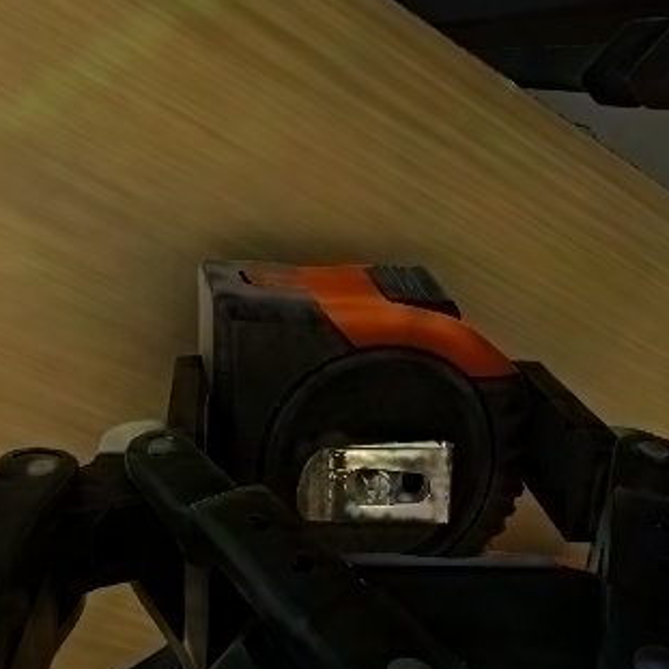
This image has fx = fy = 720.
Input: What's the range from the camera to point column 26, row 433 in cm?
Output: 17.5 centimeters.
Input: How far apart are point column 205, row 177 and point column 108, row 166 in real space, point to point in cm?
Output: 2.3 centimeters.
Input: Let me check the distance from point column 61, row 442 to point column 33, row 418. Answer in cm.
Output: 1.0 centimeters.
